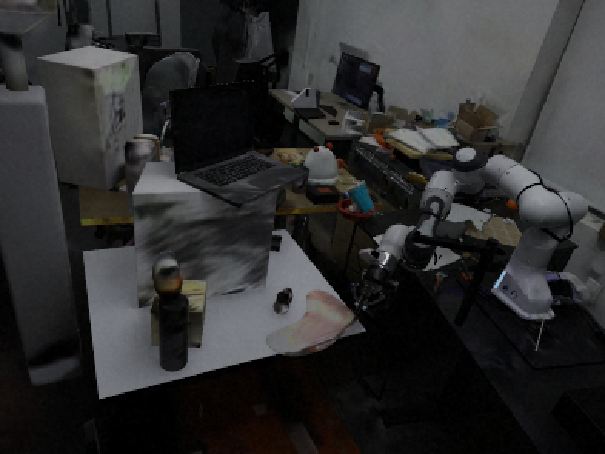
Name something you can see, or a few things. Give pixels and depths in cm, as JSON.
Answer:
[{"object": "white towel", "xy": [464, 213], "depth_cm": 220.4}, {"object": "laptop", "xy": [227, 110], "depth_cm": 143.1}, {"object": "pink cloth", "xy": [317, 330], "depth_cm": 142.9}, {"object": "blue cup", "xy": [364, 206], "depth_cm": 191.3}, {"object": "open cardboard box", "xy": [481, 123], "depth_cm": 266.2}, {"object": "tall flask", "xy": [174, 310], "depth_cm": 110.7}]

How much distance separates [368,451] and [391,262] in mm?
892

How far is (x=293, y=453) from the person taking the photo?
1.734 m

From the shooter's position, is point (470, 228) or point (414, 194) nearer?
point (470, 228)

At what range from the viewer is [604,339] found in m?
1.419

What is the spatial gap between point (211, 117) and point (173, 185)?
255 mm

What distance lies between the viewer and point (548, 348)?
1.341 meters

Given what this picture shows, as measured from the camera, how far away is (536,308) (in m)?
1.396

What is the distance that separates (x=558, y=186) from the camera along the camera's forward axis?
2660mm

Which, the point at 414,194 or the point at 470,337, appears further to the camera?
the point at 414,194

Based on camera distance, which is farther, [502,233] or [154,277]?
[502,233]

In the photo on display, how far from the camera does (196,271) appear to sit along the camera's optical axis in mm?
1431

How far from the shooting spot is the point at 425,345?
2392mm

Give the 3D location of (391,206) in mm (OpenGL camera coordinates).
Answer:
(488, 109, -2355)

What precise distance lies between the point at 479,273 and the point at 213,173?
0.879 metres

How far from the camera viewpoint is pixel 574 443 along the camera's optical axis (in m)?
1.051

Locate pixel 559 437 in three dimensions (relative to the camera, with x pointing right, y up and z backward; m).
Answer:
(0.647, -0.531, -1.061)

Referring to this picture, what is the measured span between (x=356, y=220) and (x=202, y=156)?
0.825 metres
